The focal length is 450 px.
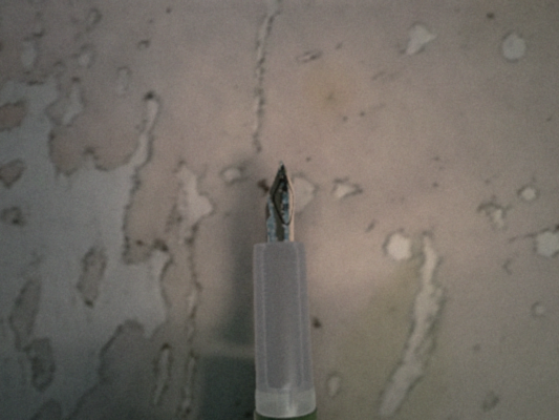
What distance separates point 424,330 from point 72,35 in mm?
109

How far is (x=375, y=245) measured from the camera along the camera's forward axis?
103 millimetres

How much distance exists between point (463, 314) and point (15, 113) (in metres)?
0.114

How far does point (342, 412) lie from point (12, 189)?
0.297 feet

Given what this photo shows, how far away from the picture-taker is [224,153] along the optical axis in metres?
0.105

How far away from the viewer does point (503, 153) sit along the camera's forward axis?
106 mm

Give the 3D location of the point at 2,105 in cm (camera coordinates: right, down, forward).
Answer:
(-6.6, -2.5, 10.7)

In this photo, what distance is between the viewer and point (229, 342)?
3.91 inches

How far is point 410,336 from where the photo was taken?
0.100m

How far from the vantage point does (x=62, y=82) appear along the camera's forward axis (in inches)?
4.24

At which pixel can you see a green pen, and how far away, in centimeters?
(285, 385), 7.9 centimeters

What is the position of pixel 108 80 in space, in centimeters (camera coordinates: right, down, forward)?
(-4.1, -3.1, 10.8)

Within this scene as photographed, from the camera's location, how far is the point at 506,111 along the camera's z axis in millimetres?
108

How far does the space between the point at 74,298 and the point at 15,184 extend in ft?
0.100

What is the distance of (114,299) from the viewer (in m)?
0.100
